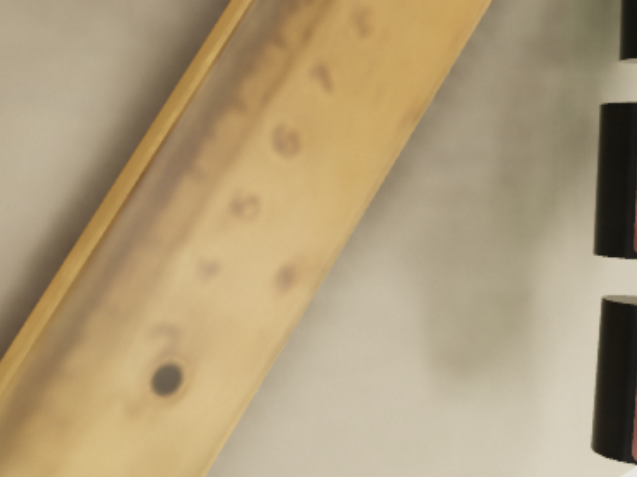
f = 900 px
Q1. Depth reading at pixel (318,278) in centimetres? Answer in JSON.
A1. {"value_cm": 13.0}

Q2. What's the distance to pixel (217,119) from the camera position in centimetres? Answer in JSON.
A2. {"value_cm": 11.3}

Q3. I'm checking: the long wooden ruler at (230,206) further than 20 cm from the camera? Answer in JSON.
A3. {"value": false}

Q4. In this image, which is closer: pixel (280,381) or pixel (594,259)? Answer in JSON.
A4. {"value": "pixel (280,381)"}

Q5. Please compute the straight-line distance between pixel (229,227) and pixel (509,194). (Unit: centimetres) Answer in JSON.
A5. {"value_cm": 6.3}

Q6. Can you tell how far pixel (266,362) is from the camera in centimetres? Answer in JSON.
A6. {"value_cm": 12.9}

